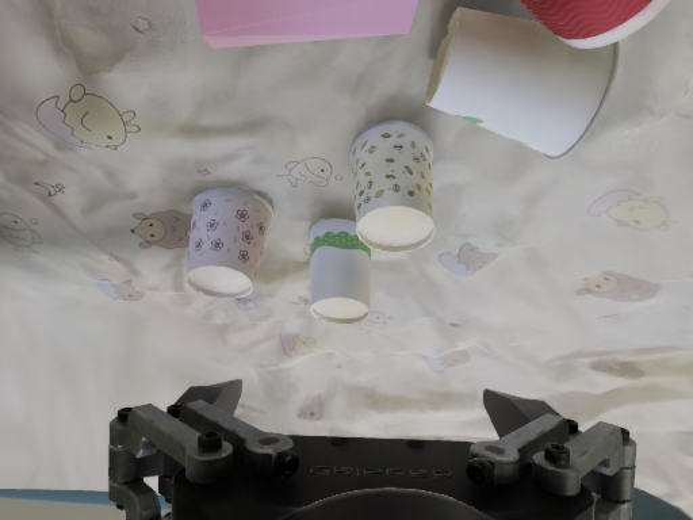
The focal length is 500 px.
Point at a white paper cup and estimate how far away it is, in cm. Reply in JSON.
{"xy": [494, 76], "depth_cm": 25.6}
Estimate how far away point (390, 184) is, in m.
0.326
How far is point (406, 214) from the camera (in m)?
0.333
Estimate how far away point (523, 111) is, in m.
0.263
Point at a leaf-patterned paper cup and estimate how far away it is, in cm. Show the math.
Location: (397, 225)
Endpoints: (390, 120), (394, 252)
Size in the image = sqrt((394 - 390)^2 + (252 - 120)^2) = 132 px
Real size ≈ 9.3 cm
Depth = focal length * real size / size in the image = 500 * 9.3 / 132 = 35.2 cm
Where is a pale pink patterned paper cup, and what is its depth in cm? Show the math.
Location: (230, 240)
Endpoints: (228, 299), (233, 188)
Size in the image = sqrt((233 - 228)^2 + (299 - 188)^2) = 111 px
Real size ≈ 9.4 cm
Depth = focal length * real size / size in the image = 500 * 9.4 / 111 = 42.3 cm
